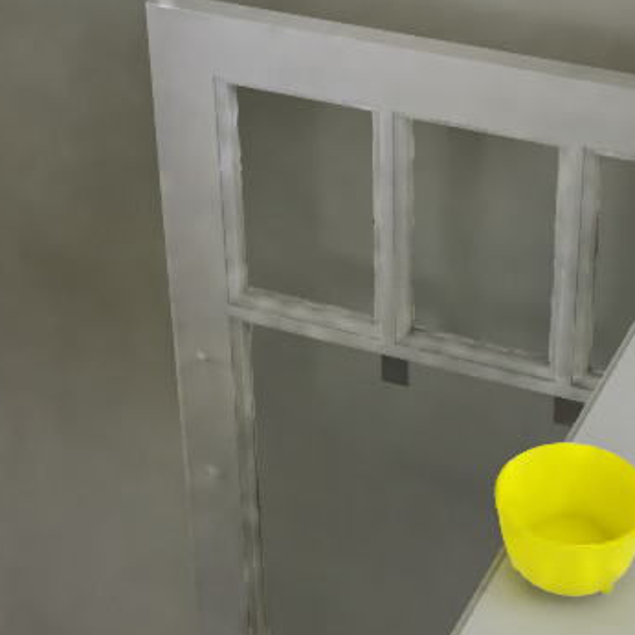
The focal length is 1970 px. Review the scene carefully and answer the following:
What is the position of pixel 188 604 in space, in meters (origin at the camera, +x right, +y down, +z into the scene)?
(-0.123, 0.271, 1.887)

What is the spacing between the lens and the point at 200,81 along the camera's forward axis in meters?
1.399

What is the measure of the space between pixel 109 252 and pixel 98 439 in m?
0.218

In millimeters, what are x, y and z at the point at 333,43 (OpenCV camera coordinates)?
(11, -187, 1335)

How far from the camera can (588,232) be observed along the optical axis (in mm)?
1349

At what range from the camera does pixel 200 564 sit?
1702mm

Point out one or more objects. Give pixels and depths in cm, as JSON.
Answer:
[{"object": "yellow cup", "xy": [571, 516], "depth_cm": 78.3}]

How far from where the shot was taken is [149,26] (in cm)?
138.9

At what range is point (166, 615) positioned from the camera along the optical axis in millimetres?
1911

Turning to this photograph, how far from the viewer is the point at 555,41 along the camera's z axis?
1370 millimetres

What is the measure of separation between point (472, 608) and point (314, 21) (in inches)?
26.72

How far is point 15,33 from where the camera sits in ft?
5.229

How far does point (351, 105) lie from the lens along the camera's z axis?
4.479 feet
